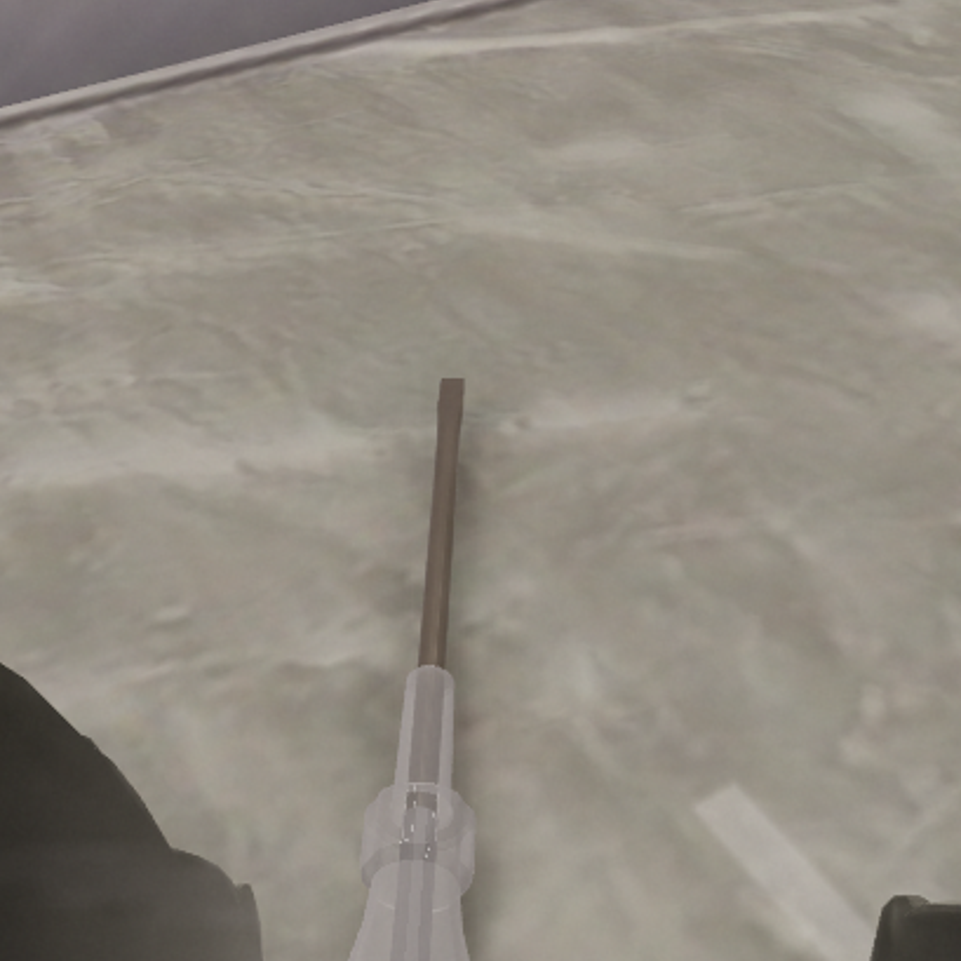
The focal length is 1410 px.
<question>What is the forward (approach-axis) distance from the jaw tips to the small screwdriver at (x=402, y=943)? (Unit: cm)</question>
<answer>2.3 centimeters</answer>
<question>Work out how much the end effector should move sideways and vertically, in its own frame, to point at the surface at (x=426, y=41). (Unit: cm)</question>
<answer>0.9 centimeters left, 4.7 centimeters up</answer>
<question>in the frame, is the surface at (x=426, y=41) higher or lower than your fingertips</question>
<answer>higher</answer>
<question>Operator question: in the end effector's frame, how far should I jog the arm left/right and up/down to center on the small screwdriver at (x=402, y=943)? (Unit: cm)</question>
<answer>0.9 centimeters left, 2.1 centimeters down</answer>
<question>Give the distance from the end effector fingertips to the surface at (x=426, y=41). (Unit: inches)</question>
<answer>8.8 inches</answer>
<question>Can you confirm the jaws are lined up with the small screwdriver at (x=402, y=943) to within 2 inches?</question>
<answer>yes</answer>
